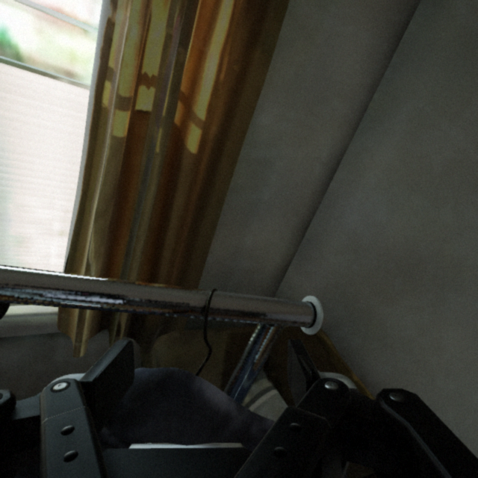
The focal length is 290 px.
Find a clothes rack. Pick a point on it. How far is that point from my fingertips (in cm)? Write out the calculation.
Where the fingertips would meet: pixel (212, 349), depth: about 15.2 cm
Clothes rack: pixel (59, 290), depth: about 19.9 cm
Ahead = object depth - fingertip depth = 19.9 - 15.2 = 4.7 cm
Right of the fingertips: about -10.9 cm
Down from the fingertips: about -2.2 cm
Distance = sqrt(ahead^2 + right^2 + down^2) = sqrt(4.7^2 + (-10.9)^2 + (-2.2)^2) = 12.1 cm
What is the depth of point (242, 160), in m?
1.309
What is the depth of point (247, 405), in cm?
137.3
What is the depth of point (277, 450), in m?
0.065
